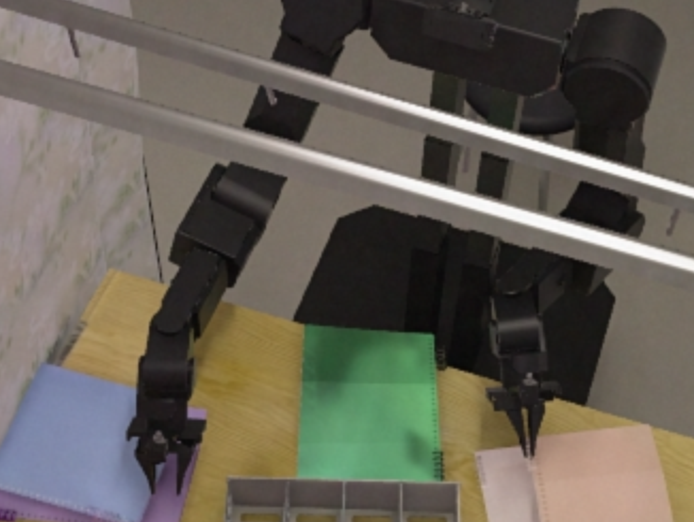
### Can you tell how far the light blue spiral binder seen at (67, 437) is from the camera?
2.05m.

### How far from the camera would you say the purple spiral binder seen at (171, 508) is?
1.99m.

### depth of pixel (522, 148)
0.77m.

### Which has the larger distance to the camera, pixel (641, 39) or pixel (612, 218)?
Pixel (612, 218).

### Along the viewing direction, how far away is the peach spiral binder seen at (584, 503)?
1.90m.

